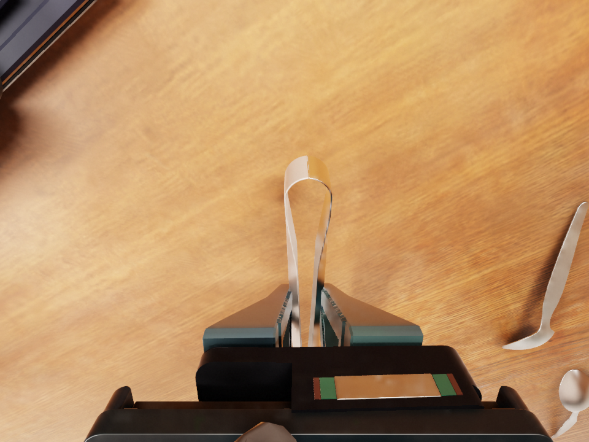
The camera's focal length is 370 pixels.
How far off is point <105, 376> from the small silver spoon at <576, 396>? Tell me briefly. ~0.374m
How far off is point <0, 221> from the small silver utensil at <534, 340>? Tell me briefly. ~0.319m
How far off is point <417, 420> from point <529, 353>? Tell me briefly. ~0.262m
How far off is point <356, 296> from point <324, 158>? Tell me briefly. ~0.102m
